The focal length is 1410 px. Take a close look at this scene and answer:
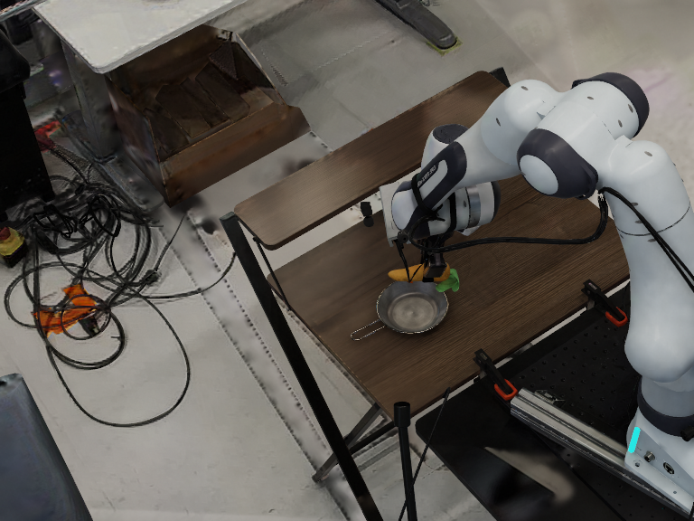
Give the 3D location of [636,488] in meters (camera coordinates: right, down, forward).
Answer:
(0.487, 0.384, 2.365)

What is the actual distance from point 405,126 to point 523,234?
1.068 ft

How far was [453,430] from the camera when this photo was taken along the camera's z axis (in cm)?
249.3

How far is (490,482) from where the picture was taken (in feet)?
7.920

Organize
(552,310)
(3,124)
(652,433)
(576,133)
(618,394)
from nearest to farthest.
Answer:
1. (576,133)
2. (652,433)
3. (618,394)
4. (552,310)
5. (3,124)

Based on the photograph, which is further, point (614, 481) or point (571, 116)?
point (614, 481)

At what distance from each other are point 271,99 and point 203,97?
0.211 metres

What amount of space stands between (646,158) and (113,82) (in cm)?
216.2

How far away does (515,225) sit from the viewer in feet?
9.242

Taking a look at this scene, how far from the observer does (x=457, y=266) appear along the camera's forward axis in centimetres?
275.8

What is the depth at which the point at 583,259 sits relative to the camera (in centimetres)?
274.1

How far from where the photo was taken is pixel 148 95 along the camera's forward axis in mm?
3977

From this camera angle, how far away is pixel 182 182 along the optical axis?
3908mm

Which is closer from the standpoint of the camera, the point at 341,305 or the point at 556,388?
the point at 556,388

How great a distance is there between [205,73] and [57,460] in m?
1.926

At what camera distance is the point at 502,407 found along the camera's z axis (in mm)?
2516

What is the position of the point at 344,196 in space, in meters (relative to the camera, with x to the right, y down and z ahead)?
(-0.004, -0.124, 2.733)
